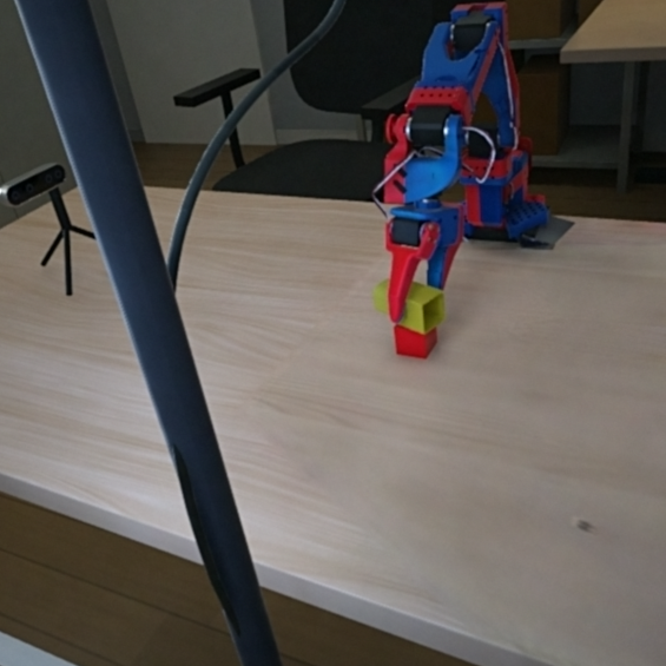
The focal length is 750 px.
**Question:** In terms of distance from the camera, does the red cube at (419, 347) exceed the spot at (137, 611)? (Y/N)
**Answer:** N

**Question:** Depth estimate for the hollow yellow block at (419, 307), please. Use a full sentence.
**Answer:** The depth of the hollow yellow block at (419, 307) is 65.6 cm.

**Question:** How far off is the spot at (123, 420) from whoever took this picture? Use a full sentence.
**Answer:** Along the camera's viewing axis, the spot at (123, 420) is 67.7 cm out.

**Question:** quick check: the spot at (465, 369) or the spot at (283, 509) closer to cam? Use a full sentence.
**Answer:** For the spot at (465, 369) versus the spot at (283, 509), closer to the camera is the spot at (283, 509).

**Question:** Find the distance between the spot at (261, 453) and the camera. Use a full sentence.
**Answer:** The estimated depth of the spot at (261, 453) from the camera is 61.1 cm.

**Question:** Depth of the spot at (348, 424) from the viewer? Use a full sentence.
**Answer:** The picture puts the spot at (348, 424) at a depth of 62.6 cm.

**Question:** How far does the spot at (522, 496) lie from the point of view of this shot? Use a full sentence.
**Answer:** The z-distance from the camera to the spot at (522, 496) is 53.1 cm.

